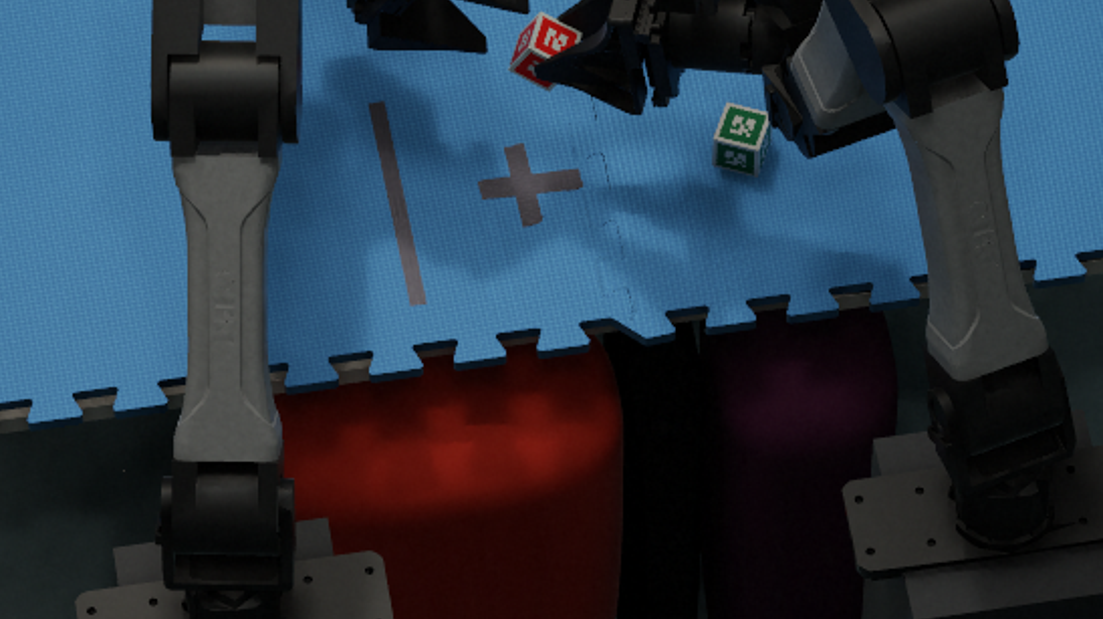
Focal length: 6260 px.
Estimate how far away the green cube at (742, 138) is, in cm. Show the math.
Real size ≈ 4.5 cm
Opposite edges: (734, 171), (750, 108)
Apparent size = √((750 − 734)² + (171 − 108)²) = 65 px
Depth = focal length × real size ÷ apparent size = 6260 × 4.5 ÷ 65 = 433.4 cm
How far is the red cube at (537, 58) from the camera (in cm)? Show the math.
Real size ≈ 4.5 cm
Opposite edges: (526, 80), (558, 21)
Apparent size = √((558 − 526)² + (80 − 21)²) = 67 px
Depth = focal length × real size ÷ apparent size = 6260 × 4.5 ÷ 67 = 420.4 cm
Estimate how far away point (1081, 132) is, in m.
4.312
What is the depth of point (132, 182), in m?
4.291
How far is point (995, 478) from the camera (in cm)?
397.5
